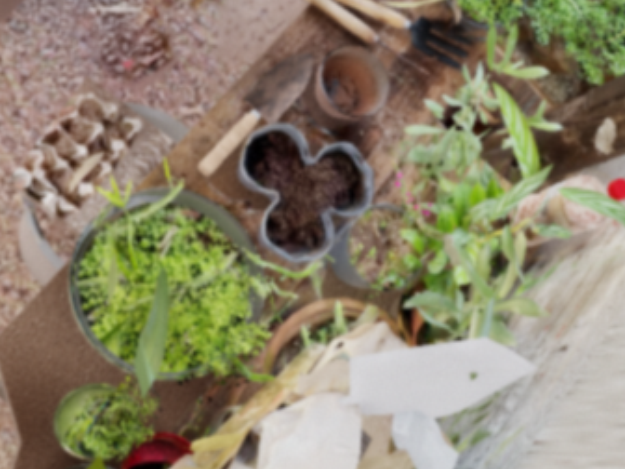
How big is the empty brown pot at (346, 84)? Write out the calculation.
Real span ≈ 11.4 cm
Opposite edges: (352, 44), (352, 118)
Span in the image = 118 − 44 = 74 px
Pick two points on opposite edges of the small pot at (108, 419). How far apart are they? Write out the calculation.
Real span ≈ 10.9 cm
Opposite edges: (54, 422), (139, 422)
Span in the image = 139 − 54 = 85 px
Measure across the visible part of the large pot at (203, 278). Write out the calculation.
Real span ≈ 28.8 cm
Opposite edges: (85, 227), (265, 345)
Span in the image = √((265 − 85)² + (345 − 227)²) = 215 px
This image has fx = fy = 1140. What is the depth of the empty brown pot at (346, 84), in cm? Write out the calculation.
Depth = focal length × real span / span in the image = 1140 × 11.4 / 74 = 175.6 cm
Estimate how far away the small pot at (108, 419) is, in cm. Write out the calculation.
Depth = focal length × real span / span in the image = 1140 × 10.9 / 85 = 146.2 cm
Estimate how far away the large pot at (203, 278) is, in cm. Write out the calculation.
Depth = focal length × real span / span in the image = 1140 × 28.8 / 215 = 152.7 cm
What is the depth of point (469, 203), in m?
1.714
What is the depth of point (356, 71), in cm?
179.5
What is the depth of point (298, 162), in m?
1.711
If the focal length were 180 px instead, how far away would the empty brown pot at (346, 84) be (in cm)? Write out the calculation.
Depth = focal length × real span / span in the image = 180 × 11.4 / 74 = 27.7 cm
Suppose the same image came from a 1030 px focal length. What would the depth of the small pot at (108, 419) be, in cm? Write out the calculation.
Depth = focal length × real span / span in the image = 1030 × 10.9 / 85 = 132.1 cm
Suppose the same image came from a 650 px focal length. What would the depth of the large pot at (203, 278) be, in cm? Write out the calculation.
Depth = focal length × real span / span in the image = 650 × 28.8 / 215 = 87.1 cm
